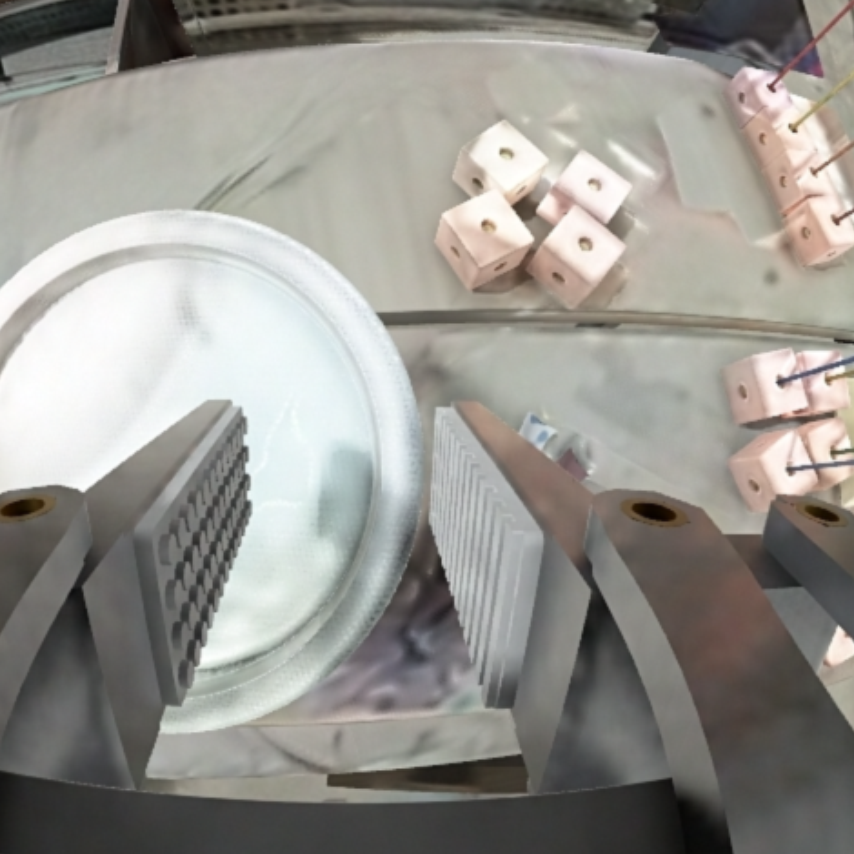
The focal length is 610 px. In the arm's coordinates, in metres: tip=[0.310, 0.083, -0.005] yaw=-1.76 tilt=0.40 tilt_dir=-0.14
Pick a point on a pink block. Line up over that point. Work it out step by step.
Pink block: pixel (487, 220)
Where the gripper would land: (345, 478)
Error right in the picture ≈ 0.058 m
Error up in the picture ≈ 0.116 m
Picture right, in the arm's axes = (cos(yaw), sin(yaw)) = (cos(-1.76), sin(-1.76)) = (-0.188, -0.982)
Picture up, in the arm's axes = (-sin(yaw), cos(yaw)) = (0.982, -0.188)
Move = error right × picture right + error up × picture up = 0.058 × (-0.188, -0.982) + 0.116 × (0.982, -0.188) = (0.103, -0.079) m
Goal = tip + move = (0.310, 0.083) + (0.103, -0.079) = (0.413, 0.004) m
Length of the move = √(0.103² + (-0.079)²) = 0.130 m
Lined up to begin with (within 0.02 m)? 0.130 ≥ 0.02, so no
